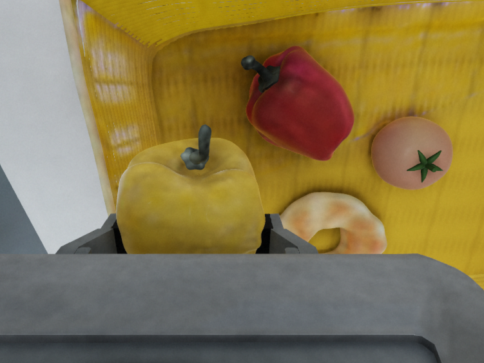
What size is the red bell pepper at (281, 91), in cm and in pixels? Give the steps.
True span ≈ 9.1 cm
Edges: (245, 57), (338, 145)
Apparent span = √((338 - 245)² + (145 - 57)²) = 128 px
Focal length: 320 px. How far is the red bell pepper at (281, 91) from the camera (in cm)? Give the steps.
Depth = focal length × true span / apparent span = 320 × 9.1 / 128 = 22.8 cm
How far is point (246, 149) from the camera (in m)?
0.285
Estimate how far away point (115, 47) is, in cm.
22.7
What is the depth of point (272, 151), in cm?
28.5
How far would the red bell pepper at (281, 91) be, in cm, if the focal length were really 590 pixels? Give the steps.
Depth = focal length × true span / apparent span = 590 × 9.1 / 128 = 41.9 cm
